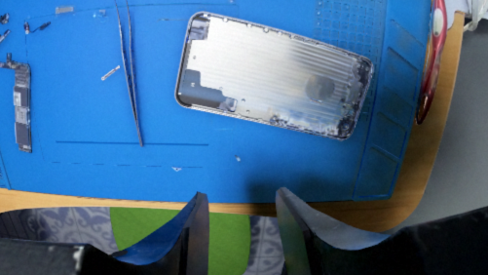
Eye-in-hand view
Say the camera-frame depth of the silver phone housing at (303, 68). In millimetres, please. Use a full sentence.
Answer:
The distance from the camera to the silver phone housing at (303, 68) is 224 millimetres.
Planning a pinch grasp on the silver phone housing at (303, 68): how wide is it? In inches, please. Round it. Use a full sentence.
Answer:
The real width of the silver phone housing at (303, 68) is roughly 3 inches.
